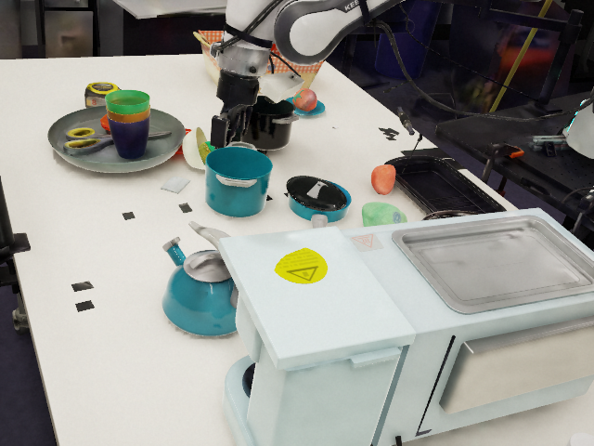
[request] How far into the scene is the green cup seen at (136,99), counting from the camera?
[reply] 1.200 metres.
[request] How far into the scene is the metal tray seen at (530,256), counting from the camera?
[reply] 0.781 metres.
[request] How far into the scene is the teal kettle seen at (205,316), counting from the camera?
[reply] 0.848 metres.
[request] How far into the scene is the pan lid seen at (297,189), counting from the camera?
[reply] 1.147 metres.
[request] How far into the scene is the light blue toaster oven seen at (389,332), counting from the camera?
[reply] 0.611 metres.
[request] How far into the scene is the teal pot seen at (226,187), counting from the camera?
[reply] 1.075 metres.
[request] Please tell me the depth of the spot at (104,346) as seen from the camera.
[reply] 0.828 metres.
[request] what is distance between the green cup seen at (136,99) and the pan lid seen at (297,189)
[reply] 0.342 metres.
